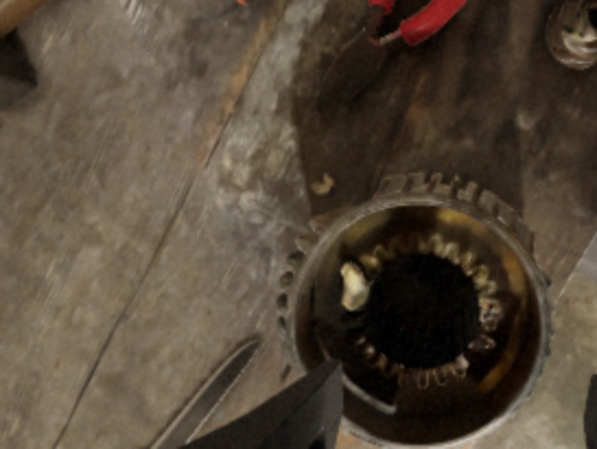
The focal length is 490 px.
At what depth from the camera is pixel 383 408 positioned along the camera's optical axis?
27.4 cm

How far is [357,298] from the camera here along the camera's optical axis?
26.5 centimetres

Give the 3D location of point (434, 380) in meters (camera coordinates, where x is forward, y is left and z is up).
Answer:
(0.263, -0.079, -0.087)

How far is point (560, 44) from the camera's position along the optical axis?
0.288 meters

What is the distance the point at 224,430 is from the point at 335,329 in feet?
0.671

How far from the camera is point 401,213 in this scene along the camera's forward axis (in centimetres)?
25.9

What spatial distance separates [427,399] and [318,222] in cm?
11.5

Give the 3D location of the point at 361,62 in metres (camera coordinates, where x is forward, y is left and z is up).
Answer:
(0.333, -0.050, 0.108)

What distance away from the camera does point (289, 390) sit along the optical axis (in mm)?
92

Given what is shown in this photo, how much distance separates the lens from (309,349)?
0.894 ft

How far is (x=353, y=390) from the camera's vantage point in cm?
27.8

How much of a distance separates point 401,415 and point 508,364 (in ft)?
0.217

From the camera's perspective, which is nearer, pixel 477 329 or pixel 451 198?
pixel 451 198

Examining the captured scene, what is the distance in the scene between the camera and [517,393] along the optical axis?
0.227 m

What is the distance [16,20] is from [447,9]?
11.62 inches
